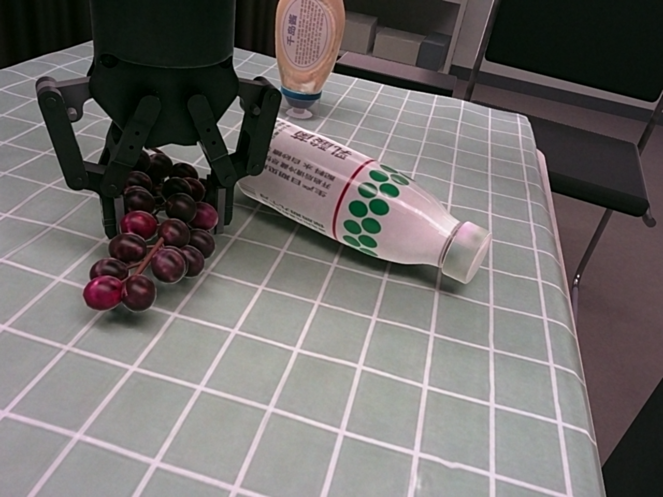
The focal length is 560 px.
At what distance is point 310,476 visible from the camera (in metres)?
0.264

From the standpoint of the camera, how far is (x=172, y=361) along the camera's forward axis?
0.310 m

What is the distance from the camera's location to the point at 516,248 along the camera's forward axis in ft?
1.546

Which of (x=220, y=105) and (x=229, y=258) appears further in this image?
(x=229, y=258)

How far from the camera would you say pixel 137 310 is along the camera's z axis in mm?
313

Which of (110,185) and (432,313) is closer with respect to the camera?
(110,185)

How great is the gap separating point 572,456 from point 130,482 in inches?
8.69

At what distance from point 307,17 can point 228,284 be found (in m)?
0.337

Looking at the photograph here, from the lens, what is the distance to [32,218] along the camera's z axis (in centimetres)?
39.9

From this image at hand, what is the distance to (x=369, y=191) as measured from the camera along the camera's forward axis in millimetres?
393

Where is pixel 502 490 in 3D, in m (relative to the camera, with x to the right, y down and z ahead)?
(0.083, 0.117, 0.272)

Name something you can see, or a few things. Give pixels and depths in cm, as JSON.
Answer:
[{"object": "beige sauce bottle", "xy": [303, 42], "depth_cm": 59.5}, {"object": "dark red grapes", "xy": [193, 235], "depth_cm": 35.4}]

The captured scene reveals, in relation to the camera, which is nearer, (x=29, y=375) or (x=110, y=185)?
(x=29, y=375)

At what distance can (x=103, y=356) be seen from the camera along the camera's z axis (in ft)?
1.001

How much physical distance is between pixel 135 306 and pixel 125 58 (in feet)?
0.430

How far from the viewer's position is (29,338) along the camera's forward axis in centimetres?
30.7

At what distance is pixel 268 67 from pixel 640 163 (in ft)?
3.540

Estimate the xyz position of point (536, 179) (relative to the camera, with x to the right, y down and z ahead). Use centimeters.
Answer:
(22.0, -7.4, 60.4)
